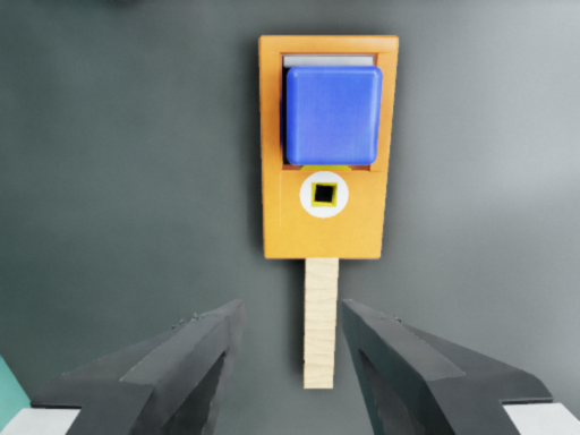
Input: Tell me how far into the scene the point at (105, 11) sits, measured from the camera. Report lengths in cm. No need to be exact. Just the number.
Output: 19
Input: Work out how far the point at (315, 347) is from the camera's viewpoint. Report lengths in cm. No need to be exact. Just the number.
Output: 23
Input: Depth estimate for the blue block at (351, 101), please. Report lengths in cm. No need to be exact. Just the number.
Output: 16
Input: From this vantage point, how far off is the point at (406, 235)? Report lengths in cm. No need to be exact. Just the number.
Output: 22
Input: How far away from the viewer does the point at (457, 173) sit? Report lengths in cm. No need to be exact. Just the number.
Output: 21
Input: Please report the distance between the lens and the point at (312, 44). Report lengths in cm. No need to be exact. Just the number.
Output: 18
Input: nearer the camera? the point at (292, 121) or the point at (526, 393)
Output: point at (526, 393)
